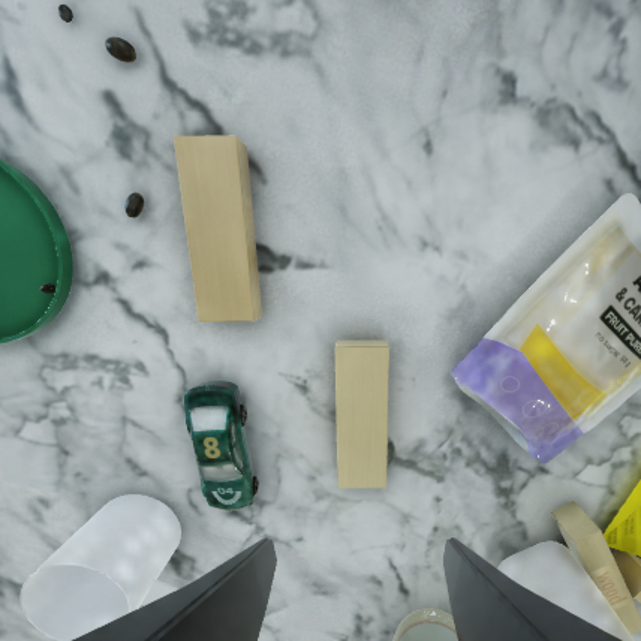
Measured from the fingertips, the dark green toy car at (x=228, y=491) is 107 millimetres away.
Relative to the jaws and in their own frame, the tan wooden block at (x=225, y=219) is 58 millimetres to the left, 79 millimetres up and 96 millimetres forward.
From the hand camera's perspective, the fruit puree pouch at (x=607, y=279) is offset from the gripper centerline by 56 millimetres up.
The lateral and vertical move bringing the gripper in line with the surface at (x=421, y=3) is 24 millimetres to the right and 155 millimetres up.
The gap between the jaw tips and the wooden block at (x=352, y=427) is about 73 millimetres.
